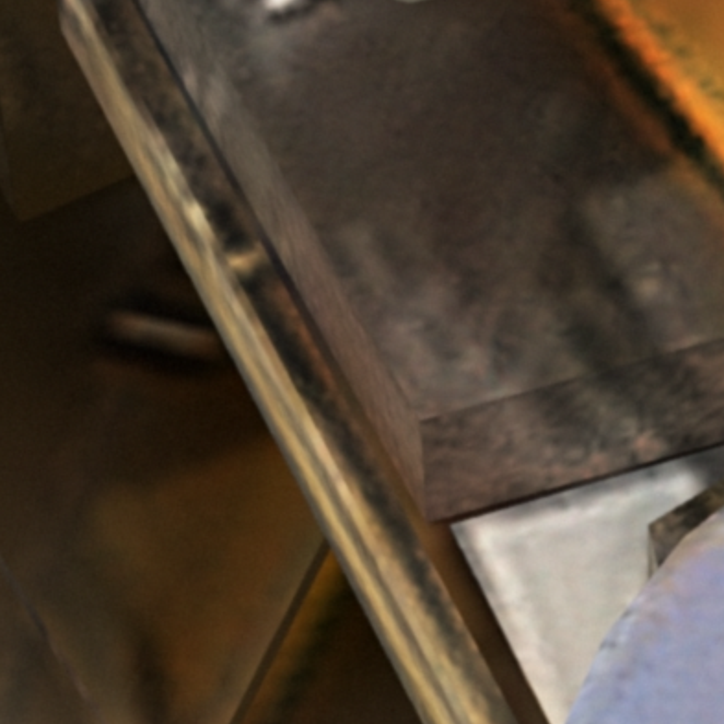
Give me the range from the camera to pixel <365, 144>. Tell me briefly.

The range from the camera to pixel <365, 144> is 56.7 cm.

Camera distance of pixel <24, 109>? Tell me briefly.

The distance between the lens and pixel <24, 109> is 74.6 cm.

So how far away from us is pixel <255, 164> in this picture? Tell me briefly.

Looking through the camera, pixel <255, 164> is about 57.6 cm away.

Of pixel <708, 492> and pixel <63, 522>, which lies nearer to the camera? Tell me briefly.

Between pixel <63, 522> and pixel <708, 492>, the nearer to the camera turns out to be pixel <708, 492>.

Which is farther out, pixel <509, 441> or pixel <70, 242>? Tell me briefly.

For pixel <509, 441> versus pixel <70, 242>, the deeper object is pixel <70, 242>.

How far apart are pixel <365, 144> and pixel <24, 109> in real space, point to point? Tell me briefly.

The direct distance between pixel <365, 144> and pixel <24, 109> works out to 18.5 cm.

